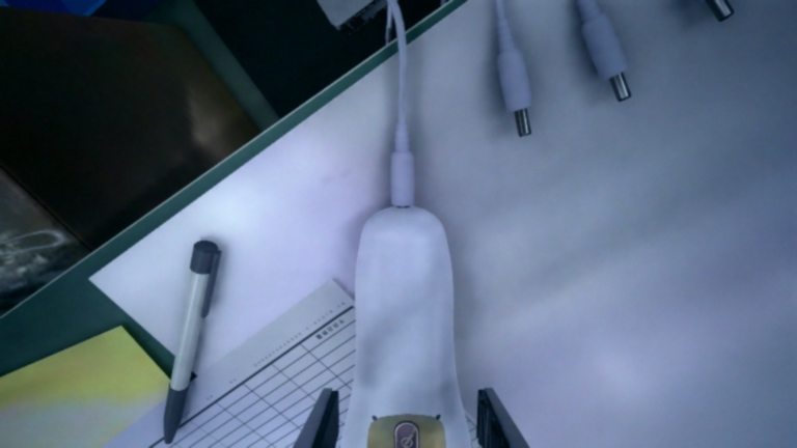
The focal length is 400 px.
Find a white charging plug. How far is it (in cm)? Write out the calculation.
Pixel: (403, 162)
Edge pixels: (403, 123), (403, 208)
Span in pixels = 208 − 123 = 85 px
True span ≈ 3.7 cm
Distance = focal length × true span / span in pixels = 400 × 3.7 / 85 = 17.4 cm
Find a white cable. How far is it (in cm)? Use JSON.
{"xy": [403, 65], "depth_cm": 16.6}
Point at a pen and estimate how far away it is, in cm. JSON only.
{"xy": [205, 264], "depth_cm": 20.2}
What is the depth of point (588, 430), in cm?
26.3
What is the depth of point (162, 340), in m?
0.23
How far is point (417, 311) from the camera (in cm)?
17.6
